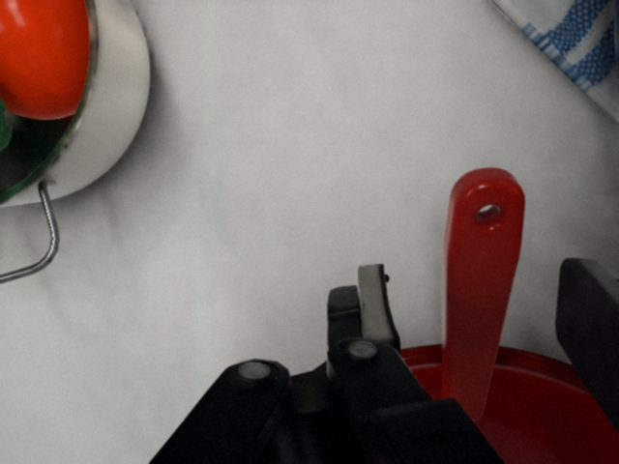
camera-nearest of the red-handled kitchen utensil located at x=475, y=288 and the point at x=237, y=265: red-handled kitchen utensil located at x=475, y=288
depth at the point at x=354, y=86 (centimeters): 24.1
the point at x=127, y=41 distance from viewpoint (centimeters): 21.1
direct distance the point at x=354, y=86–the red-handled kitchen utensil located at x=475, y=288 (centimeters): 10.0
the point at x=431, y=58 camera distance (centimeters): 24.0
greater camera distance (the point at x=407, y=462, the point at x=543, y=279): point at x=543, y=279
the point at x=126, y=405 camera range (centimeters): 25.3
